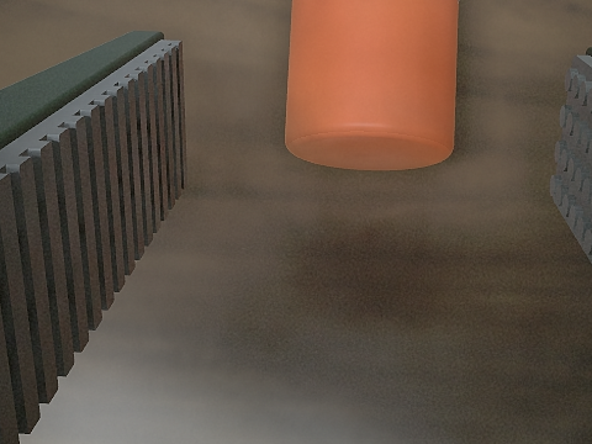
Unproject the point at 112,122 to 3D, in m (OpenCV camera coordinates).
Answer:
(-0.019, -0.010, 0.084)

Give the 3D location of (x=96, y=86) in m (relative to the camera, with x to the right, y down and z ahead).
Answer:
(-0.021, -0.014, 0.086)

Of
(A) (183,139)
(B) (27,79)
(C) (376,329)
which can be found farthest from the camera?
(C) (376,329)

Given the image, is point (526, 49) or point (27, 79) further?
point (526, 49)

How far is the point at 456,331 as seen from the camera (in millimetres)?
138

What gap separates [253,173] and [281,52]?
2.3cm

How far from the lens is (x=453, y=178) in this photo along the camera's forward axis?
0.464 ft

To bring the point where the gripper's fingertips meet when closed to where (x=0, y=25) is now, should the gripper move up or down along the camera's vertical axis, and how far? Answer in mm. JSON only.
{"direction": "up", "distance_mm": 21}

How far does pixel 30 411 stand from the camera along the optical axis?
0.215 ft

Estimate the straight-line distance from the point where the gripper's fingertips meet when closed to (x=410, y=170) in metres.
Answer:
0.026

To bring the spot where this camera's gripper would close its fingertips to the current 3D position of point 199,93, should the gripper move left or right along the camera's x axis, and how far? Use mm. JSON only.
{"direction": "left", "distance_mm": 29}

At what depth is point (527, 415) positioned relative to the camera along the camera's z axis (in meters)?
0.135

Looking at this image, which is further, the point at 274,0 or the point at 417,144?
the point at 274,0

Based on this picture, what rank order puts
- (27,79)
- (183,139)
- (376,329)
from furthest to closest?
(376,329) → (183,139) → (27,79)

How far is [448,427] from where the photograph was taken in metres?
0.135

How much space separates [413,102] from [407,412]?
0.054 meters

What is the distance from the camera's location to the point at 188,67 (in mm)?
147

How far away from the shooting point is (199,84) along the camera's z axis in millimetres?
147

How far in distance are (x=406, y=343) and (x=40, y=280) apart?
0.275 feet

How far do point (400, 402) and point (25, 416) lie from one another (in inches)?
3.29

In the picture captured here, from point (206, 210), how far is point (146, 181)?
1.80 inches

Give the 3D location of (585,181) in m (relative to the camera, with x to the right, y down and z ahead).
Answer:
(0.036, -0.005, 0.098)

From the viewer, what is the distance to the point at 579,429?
0.134 m

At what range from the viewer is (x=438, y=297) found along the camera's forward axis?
13.9 centimetres

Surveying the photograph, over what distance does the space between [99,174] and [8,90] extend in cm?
1.2

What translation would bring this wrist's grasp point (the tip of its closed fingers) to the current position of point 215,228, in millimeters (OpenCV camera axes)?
(-25, 17, 25)

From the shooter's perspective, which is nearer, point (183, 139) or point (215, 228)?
point (183, 139)
